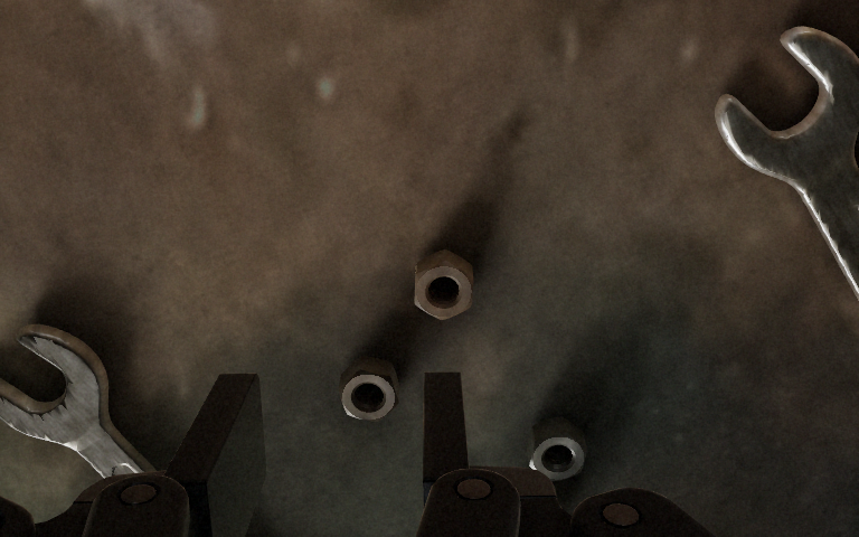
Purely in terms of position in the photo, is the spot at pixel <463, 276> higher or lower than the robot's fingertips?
higher
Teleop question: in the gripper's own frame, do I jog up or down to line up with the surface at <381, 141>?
up
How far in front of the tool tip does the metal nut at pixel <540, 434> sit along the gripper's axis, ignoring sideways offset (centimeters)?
about 6.7 cm
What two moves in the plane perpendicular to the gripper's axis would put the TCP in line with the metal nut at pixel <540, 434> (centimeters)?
right: 4.5 cm / down: 4.0 cm
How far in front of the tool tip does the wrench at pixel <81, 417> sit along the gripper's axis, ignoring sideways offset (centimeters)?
about 6.6 cm
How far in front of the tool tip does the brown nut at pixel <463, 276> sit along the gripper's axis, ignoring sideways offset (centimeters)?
about 6.0 cm
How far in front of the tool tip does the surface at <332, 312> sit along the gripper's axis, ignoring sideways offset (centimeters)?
about 7.1 cm
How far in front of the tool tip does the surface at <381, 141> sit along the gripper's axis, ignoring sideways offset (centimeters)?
about 6.7 cm
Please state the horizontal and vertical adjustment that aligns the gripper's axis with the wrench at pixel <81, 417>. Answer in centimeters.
left: 7.8 cm / down: 3.5 cm
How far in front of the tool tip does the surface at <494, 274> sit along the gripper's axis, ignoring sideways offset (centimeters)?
about 7.0 cm
